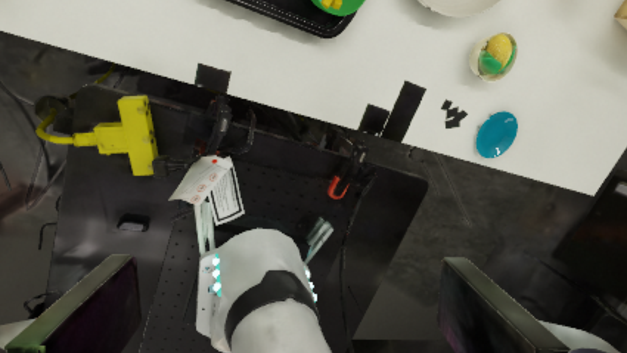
depth of the toy corn located at 497,62
Report lengths in mm. 591 millimeters.
I want to know how far the spot at pixel 527,352 is from the toy corn located at 497,62. Report lengths in mm. 634 millimeters.
Am I right that the spot at pixel 527,352 is closer to the camera than the spot at pixel 235,185, or not? Answer yes or no. Yes.
